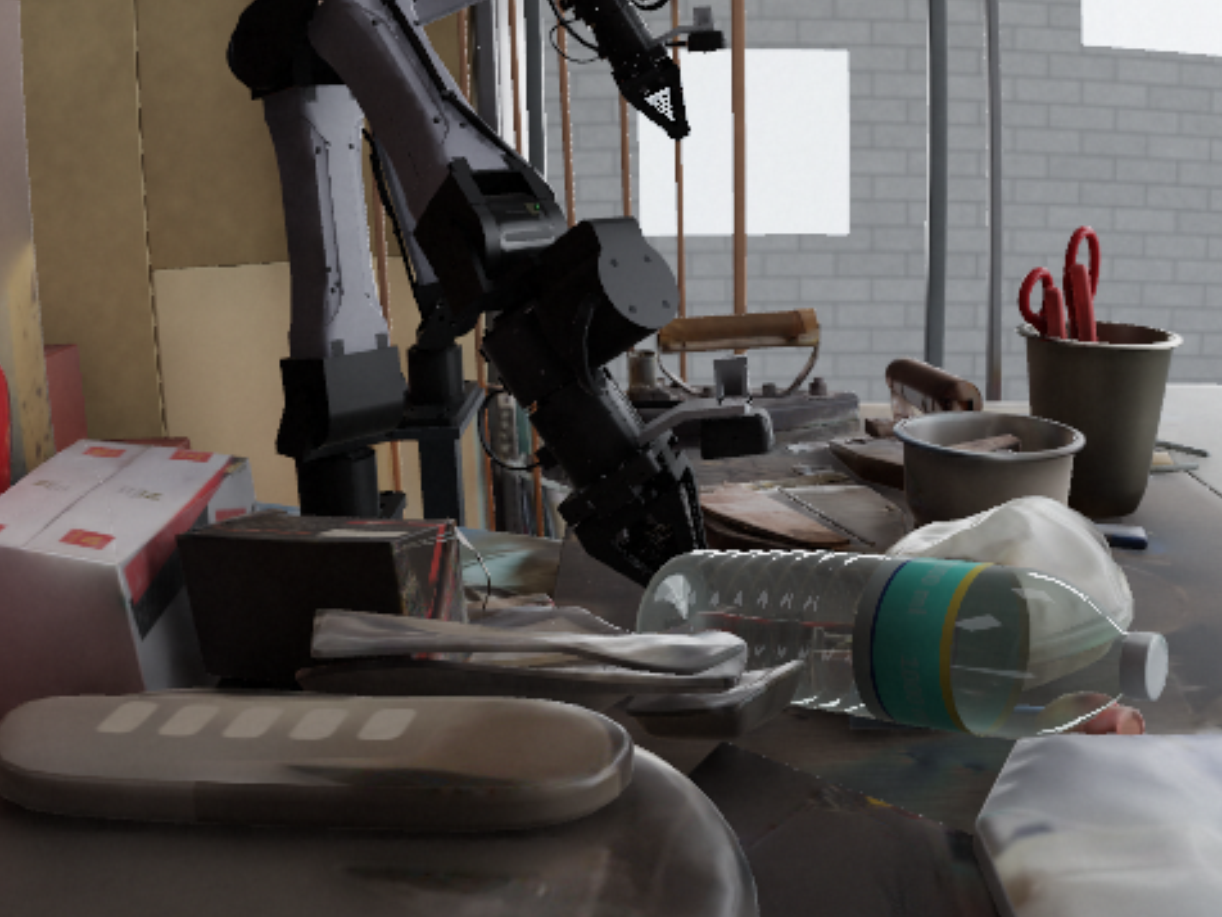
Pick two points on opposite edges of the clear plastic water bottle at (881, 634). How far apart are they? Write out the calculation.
Actual span ≈ 8.0 cm
Endpoints: (871, 719), (891, 555)
Span in the image = sqrt((891 - 871)^2 + (719 - 555)^2) = 165 px
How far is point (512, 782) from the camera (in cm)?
40.2
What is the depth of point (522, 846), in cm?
39.6
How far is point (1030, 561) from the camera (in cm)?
68.6
